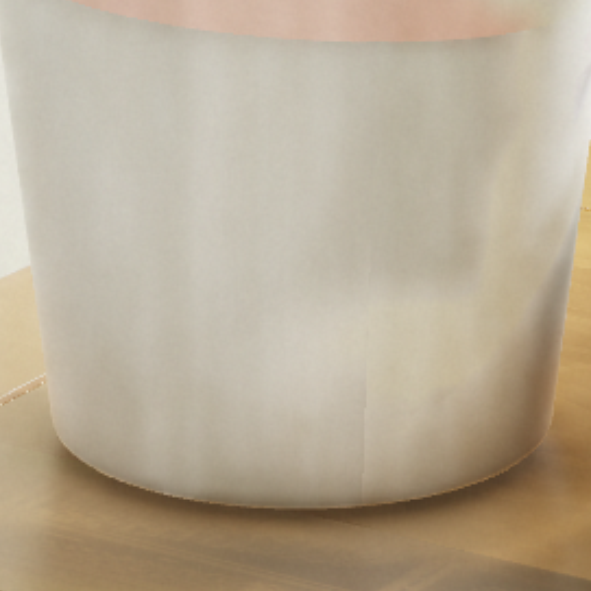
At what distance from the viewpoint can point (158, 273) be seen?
1.23m

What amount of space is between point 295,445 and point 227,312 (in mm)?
47

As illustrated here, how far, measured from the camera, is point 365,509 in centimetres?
125.8

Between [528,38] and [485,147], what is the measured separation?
0.112 feet

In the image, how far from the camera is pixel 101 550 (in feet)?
4.03

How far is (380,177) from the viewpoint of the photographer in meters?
1.21

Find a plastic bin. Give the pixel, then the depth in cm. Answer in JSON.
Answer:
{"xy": [332, 312], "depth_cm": 122.6}

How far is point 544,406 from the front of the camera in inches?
50.93

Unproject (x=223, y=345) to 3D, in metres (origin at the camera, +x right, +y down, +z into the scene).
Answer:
(-0.021, 0.015, 1.233)

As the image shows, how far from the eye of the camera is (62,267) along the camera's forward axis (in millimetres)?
1262

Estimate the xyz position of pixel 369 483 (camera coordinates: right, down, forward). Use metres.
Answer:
(0.022, 0.056, 1.251)

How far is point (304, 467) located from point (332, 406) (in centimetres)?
2.2

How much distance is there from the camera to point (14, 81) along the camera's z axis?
1260 mm

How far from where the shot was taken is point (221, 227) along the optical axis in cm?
121.7

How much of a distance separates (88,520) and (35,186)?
0.10 meters
